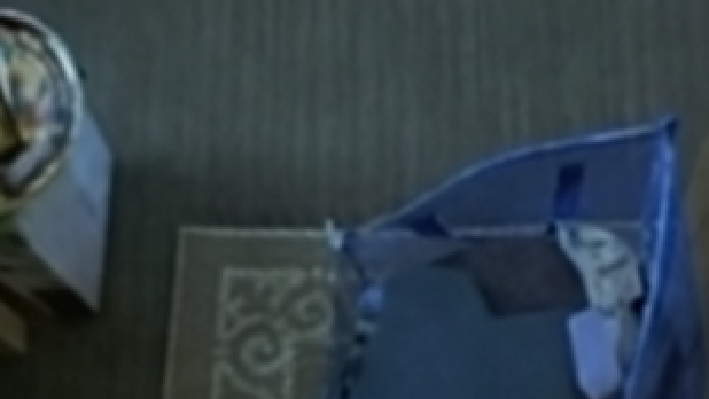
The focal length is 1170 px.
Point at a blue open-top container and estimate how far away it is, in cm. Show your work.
Pixel: (476, 202)
Endpoints: (323, 384), (703, 337)
Apparent size = sqrt((703 - 323)**2 + (384 - 337)**2) = 383 px
Actual size ~ 35.4 cm
Distance from the camera = focal length * actual size / apparent size = 1170 * 35.4 / 383 = 108.1 cm
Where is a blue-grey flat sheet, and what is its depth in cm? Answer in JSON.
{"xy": [430, 342], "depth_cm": 118.3}
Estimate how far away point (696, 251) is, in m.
1.413
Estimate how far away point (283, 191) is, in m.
1.761
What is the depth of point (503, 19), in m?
1.761
